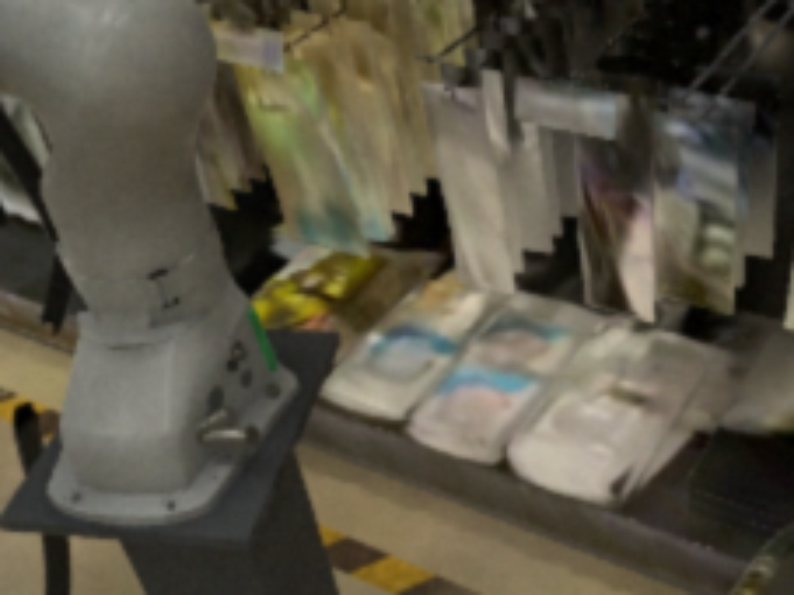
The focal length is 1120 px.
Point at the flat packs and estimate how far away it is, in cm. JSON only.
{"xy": [613, 414], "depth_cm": 135.4}
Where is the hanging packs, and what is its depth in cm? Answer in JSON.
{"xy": [722, 208], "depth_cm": 101.6}
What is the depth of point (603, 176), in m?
1.078
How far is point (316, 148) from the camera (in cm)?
122.9
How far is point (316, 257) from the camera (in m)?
1.630
